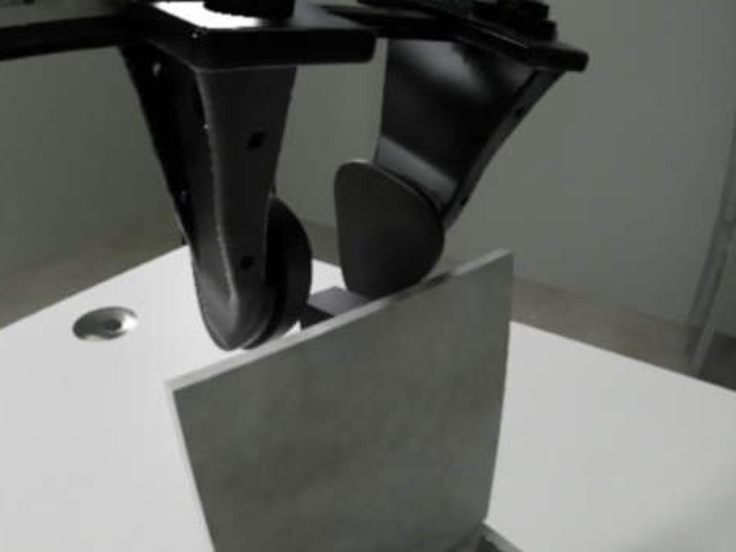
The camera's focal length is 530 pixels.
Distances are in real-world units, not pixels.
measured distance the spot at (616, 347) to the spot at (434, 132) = 76.8 inches.
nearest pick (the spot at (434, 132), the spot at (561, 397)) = The spot at (434, 132).
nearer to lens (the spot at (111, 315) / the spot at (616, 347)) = The spot at (111, 315).
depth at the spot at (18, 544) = 9.5 inches.
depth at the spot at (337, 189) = 6.4 inches.
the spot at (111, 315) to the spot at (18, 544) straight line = 11.1 inches.
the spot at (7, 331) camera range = 17.6 inches.
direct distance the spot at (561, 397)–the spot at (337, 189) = 13.2 inches.
